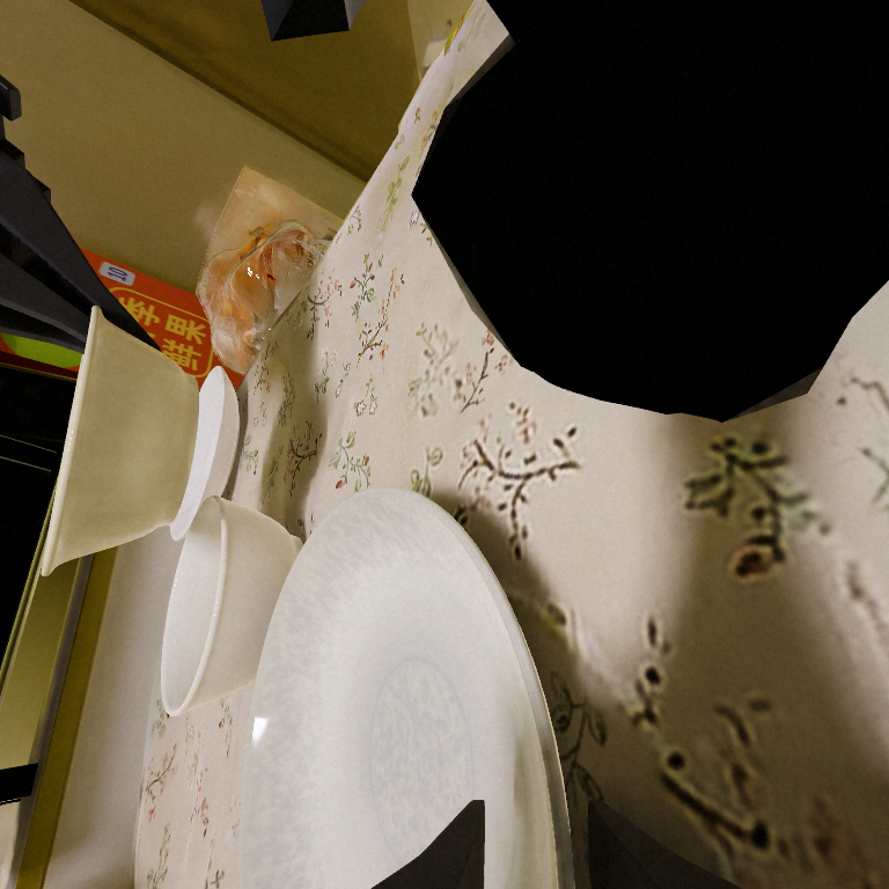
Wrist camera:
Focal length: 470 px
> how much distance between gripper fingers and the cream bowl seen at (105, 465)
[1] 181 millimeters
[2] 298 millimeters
1
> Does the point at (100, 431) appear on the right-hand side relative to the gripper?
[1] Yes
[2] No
2
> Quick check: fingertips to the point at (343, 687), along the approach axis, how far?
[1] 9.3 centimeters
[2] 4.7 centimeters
1
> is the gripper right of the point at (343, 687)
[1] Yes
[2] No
1
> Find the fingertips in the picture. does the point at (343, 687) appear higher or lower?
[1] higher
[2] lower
1
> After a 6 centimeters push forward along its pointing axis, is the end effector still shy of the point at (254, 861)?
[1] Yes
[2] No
1
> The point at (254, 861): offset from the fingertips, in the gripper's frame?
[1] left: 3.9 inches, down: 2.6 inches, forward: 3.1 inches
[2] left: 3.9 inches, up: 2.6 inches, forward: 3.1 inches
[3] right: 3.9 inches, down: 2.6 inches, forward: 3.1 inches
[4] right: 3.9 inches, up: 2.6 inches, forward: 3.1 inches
1
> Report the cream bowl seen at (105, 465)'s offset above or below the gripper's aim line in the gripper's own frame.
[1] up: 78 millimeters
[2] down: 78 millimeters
1
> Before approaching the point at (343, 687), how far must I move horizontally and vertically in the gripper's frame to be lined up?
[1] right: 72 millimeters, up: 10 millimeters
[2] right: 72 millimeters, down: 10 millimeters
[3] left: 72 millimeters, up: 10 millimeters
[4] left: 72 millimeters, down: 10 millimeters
4
